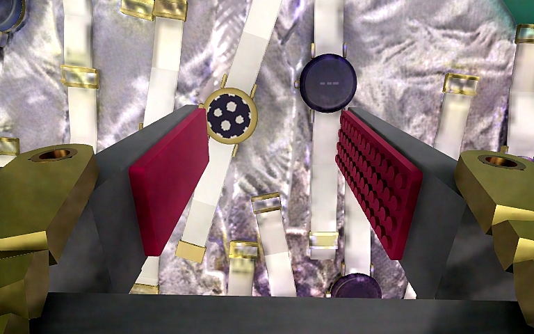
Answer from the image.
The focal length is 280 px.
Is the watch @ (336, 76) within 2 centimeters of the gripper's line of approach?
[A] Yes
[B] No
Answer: [B] No
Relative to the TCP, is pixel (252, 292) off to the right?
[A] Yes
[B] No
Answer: [B] No
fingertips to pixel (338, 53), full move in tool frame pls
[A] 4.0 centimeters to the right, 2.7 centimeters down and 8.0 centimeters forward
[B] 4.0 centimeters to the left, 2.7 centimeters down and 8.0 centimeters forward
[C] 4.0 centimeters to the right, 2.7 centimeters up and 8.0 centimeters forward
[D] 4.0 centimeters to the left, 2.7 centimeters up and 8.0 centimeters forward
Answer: [C] 4.0 centimeters to the right, 2.7 centimeters up and 8.0 centimeters forward
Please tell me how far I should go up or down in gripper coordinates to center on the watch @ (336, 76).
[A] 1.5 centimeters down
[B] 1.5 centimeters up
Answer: [B] 1.5 centimeters up
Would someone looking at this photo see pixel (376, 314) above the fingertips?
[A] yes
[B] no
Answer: [B] no
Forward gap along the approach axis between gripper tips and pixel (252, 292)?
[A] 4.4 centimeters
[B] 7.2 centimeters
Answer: [A] 4.4 centimeters
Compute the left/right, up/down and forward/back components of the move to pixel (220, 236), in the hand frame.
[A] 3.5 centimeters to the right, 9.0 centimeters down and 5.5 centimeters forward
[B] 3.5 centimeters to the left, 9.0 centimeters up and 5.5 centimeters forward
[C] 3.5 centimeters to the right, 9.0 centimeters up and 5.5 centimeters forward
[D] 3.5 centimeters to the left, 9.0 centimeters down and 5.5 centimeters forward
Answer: [D] 3.5 centimeters to the left, 9.0 centimeters down and 5.5 centimeters forward
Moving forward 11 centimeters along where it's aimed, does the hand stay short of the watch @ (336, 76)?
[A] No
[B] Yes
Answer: [A] No
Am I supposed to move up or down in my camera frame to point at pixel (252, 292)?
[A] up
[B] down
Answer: [B] down
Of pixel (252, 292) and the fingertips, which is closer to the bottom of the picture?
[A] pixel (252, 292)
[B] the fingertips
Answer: [A] pixel (252, 292)
